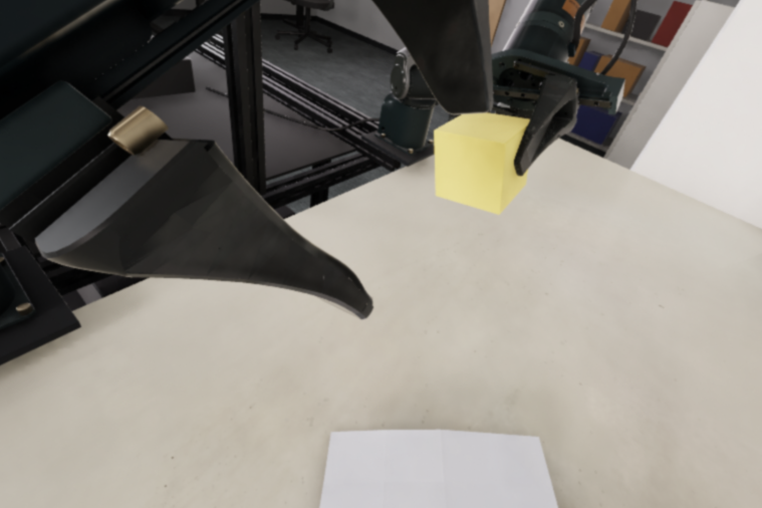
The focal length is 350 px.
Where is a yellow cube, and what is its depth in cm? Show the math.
Location: (461, 166)
Opposite edges: (434, 161), (513, 164)
Apparent size = √((513 - 434)² + (164 - 161)²) = 79 px
Real size ≈ 6.3 cm
Distance = focal length · real size / apparent size = 350 · 6.3 / 79 = 27.9 cm
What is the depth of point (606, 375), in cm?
40.8
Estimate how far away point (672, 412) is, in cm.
38.8
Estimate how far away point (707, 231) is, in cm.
76.5
